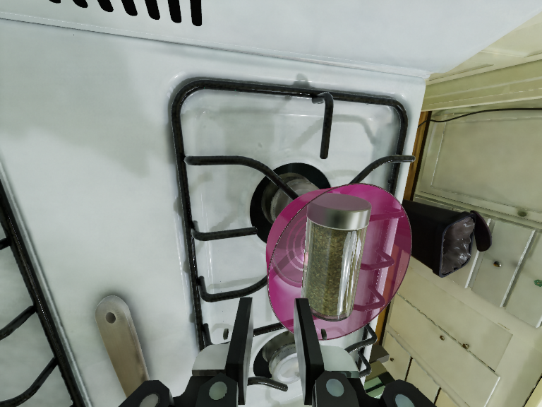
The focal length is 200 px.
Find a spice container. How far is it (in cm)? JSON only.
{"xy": [334, 251], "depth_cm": 13.7}
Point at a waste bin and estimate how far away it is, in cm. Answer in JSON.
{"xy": [451, 228], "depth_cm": 115.2}
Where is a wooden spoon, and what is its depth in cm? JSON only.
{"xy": [123, 361], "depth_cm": 18.3}
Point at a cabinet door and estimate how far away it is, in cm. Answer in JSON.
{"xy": [472, 376], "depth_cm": 125.6}
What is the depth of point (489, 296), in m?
1.12
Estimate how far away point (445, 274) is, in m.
1.15
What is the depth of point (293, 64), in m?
0.17
